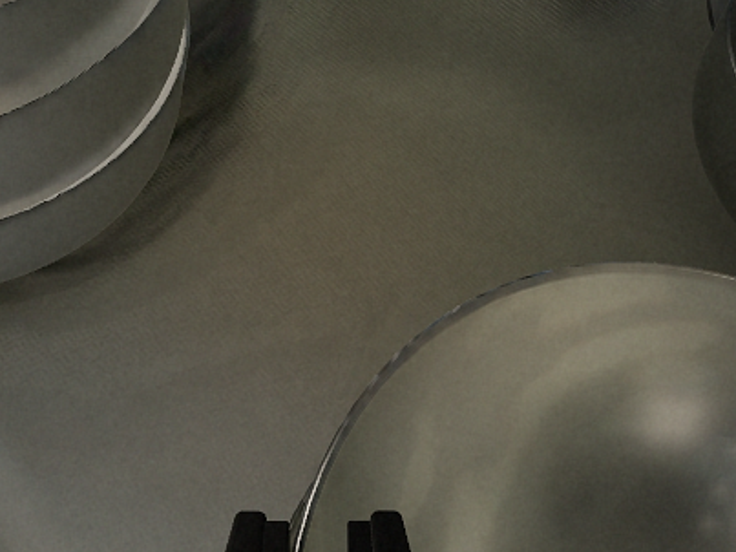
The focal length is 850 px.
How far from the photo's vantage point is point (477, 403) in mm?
145

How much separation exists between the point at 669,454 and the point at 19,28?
13.1cm

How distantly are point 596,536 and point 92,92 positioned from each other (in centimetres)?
12.0

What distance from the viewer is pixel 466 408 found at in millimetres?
144

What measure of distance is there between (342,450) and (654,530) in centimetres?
6.9

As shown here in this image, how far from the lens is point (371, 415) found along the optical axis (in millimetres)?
126

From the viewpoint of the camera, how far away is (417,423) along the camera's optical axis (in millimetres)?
138

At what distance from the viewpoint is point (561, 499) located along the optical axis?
0.156 metres

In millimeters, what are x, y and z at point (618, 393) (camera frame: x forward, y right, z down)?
(154, 44, 21)

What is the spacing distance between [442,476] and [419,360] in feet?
0.082

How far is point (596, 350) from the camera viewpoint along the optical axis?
0.150 metres

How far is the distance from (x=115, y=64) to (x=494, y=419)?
0.091 meters

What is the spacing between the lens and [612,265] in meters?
0.138

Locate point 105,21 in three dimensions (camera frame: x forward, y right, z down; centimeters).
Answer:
(14.2, -4.5, -4.4)

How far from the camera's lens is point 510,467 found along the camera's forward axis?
15.2cm

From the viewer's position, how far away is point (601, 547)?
15.7 centimetres

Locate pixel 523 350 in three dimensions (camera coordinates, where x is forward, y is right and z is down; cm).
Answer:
(14.5, 2.6, 1.2)
